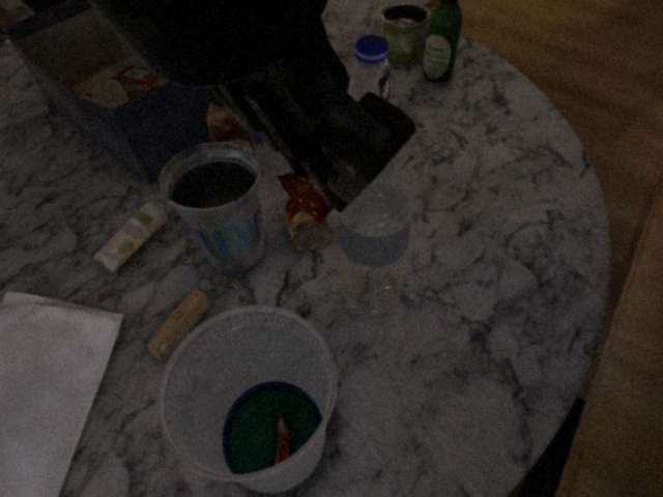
Tell me which of the clear water bottle at [381, 265] and the small white tube at [121, 251] sits nearer to the lens. The clear water bottle
Tell me which of point [408, 269] and the red sachet at [308, 200] sits nearer to the lens. The red sachet at [308, 200]
Tell me which of the wooden block at [178, 327] and point [335, 36] sits nearer to the lens. The wooden block at [178, 327]
